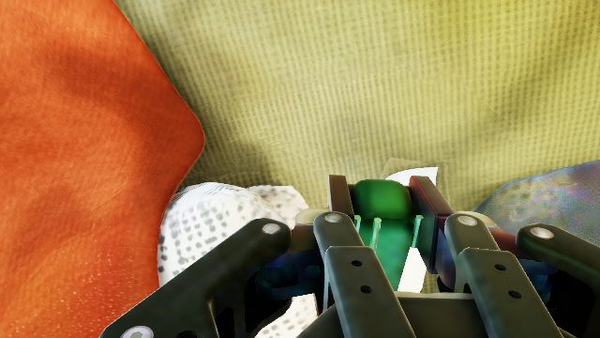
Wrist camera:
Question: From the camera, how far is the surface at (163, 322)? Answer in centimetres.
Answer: 8.2 centimetres from the camera.

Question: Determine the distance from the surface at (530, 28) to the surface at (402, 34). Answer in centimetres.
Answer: Just about 10.4 centimetres.

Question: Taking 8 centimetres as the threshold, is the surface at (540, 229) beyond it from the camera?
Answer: Yes.

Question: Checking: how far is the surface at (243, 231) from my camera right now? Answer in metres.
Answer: About 0.115 metres from the camera.

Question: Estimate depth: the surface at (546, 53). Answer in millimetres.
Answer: Somewhere near 345 millimetres.

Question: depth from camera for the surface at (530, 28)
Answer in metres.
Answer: Maybe 0.334 metres.

